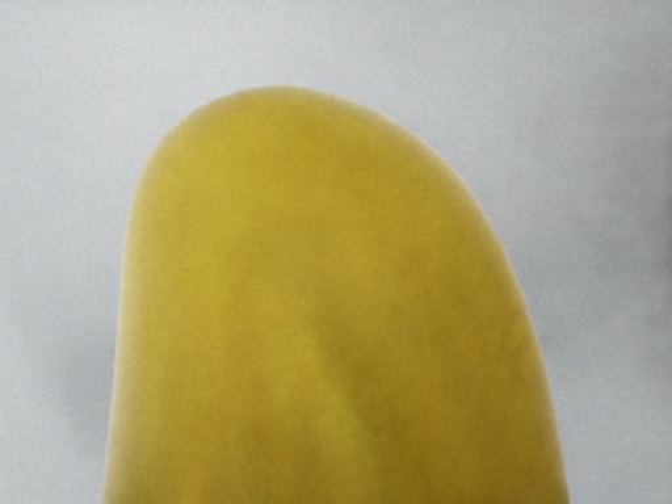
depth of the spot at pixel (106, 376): 6.6 in.
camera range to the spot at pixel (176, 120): 6.0 in.
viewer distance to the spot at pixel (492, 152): 6.2 in.
